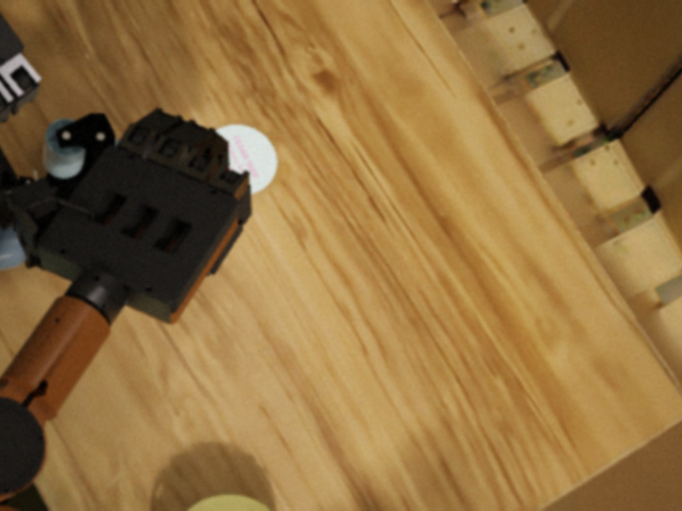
Along the viewing direction, how far away is pixel <83, 213>? No need to be exact. Say it as you would aloud. one hundred twenty-three centimetres
Based on this photo, what's the distance between pixel <35, 392> and pixel <11, 203>? No need to be exact. Say it as you would aloud. seventeen centimetres
Tell which is farther away: pixel <11, 203> or pixel <559, 99>. pixel <559, 99>
Find the real distance, not the image one, between pixel <83, 213> and pixel <559, 99>. No need to be exact. Say it as you would aloud. one hundred twenty-four centimetres
